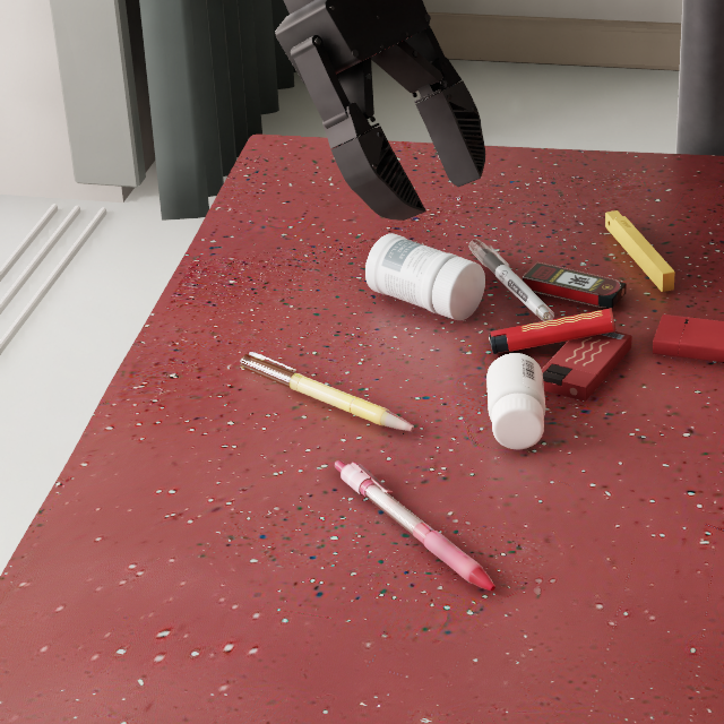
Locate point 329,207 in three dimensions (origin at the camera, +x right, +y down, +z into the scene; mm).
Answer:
(-24, -115, 1315)

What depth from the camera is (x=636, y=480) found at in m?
1.01

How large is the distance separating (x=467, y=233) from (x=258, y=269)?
0.15 m

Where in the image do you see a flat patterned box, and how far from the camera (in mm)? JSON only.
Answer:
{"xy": [608, 295], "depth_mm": 1168}

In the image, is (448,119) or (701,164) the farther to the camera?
(701,164)

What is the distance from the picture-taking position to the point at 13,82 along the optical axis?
2514 mm

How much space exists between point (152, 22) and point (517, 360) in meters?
1.37

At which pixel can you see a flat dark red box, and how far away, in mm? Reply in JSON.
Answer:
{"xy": [578, 354], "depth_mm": 1105}

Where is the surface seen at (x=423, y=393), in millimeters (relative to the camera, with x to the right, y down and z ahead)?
(38, 19, 1095)

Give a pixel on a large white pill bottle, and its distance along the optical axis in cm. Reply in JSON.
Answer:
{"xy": [404, 257], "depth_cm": 116.8}

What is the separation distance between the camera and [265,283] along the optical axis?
1.22 metres

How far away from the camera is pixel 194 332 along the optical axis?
1.17 metres

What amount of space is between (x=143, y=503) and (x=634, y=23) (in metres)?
2.06

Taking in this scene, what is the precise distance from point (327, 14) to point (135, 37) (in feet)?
5.06

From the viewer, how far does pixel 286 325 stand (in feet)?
3.85

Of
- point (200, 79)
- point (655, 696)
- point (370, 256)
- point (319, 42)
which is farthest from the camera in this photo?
point (200, 79)

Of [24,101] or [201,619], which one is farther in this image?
[24,101]

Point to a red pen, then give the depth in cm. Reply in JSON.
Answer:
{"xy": [482, 579], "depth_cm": 92.4}

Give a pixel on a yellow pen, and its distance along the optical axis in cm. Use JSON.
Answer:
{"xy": [283, 378], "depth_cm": 110.3}

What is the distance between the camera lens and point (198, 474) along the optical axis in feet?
3.38

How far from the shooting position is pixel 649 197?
1.31 m

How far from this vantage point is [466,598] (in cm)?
92.3
